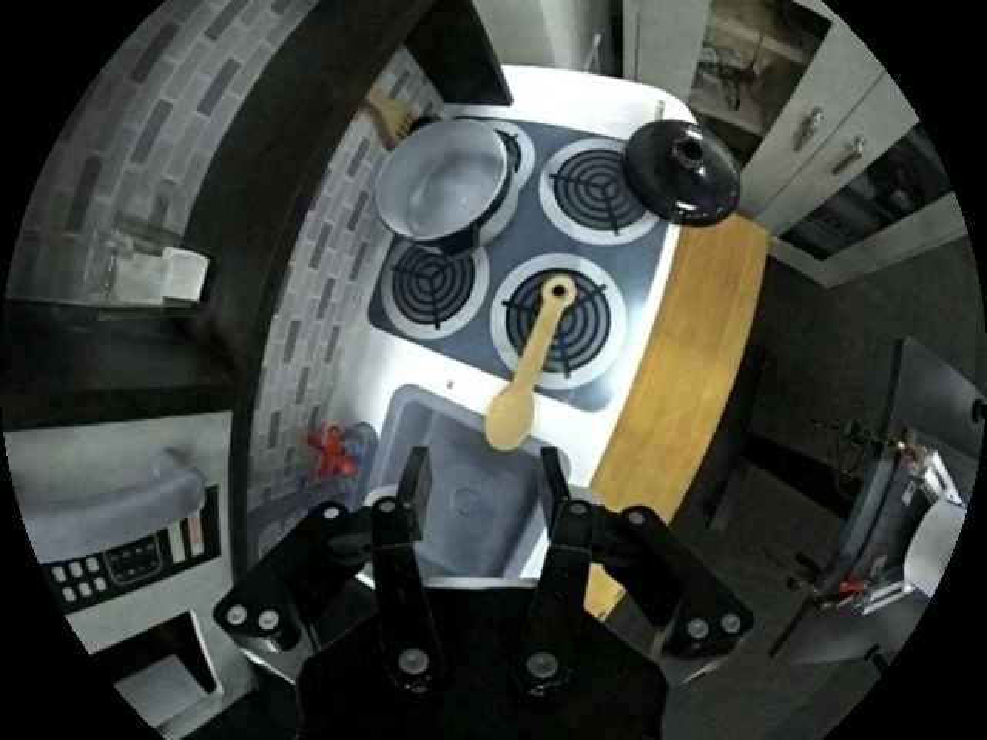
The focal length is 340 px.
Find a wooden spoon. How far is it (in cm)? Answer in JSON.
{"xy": [508, 403], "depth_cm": 28.4}
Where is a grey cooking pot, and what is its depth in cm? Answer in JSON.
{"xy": [438, 205], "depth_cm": 31.1}
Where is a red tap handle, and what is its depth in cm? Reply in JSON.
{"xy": [336, 450], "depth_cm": 29.3}
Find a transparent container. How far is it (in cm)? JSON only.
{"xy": [144, 252], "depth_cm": 7.9}
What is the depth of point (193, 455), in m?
0.100
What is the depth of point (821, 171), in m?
0.413
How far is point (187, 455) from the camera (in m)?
0.097
